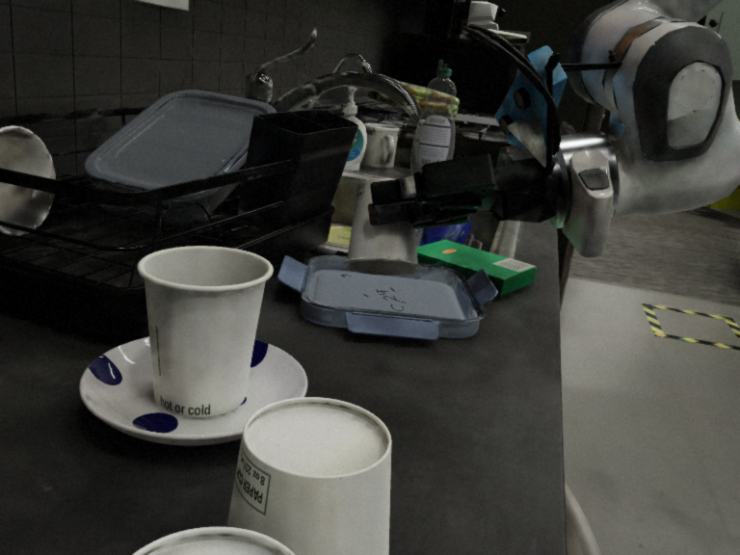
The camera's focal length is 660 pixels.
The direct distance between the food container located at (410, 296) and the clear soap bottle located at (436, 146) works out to 73.6 cm.
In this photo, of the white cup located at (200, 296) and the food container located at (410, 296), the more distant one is the food container.
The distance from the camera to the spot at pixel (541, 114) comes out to 59.4 cm.
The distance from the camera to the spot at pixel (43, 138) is 78.1 cm.
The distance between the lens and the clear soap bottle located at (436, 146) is 134.7 cm.
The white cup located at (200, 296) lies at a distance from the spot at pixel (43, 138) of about 53.3 cm.
